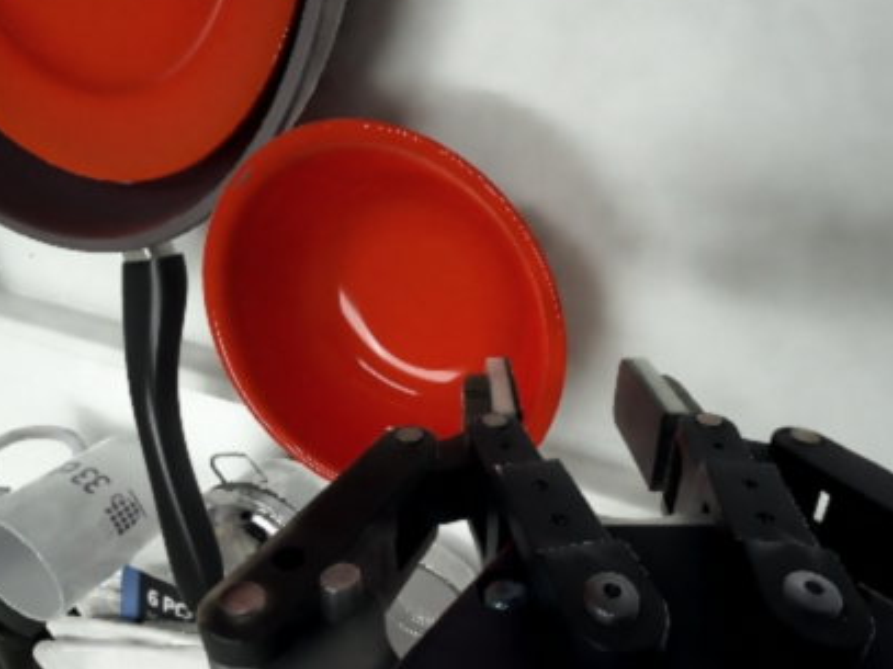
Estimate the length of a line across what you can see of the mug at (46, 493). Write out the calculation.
Real size ≈ 11.9 cm
Edges: (0, 435), (111, 574)
Size in the image = sqrt((111 - 0)^2 + (574 - 435)^2) = 178 px
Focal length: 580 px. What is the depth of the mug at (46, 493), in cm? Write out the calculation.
Distance from the camera = focal length * real size / size in the image = 580 * 11.9 / 178 = 38.8 cm
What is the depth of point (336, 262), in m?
0.285
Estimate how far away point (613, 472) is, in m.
0.277
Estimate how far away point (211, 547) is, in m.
0.299
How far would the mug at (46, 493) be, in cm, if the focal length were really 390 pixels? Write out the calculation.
Distance from the camera = focal length * real size / size in the image = 390 * 11.9 / 178 = 26.1 cm
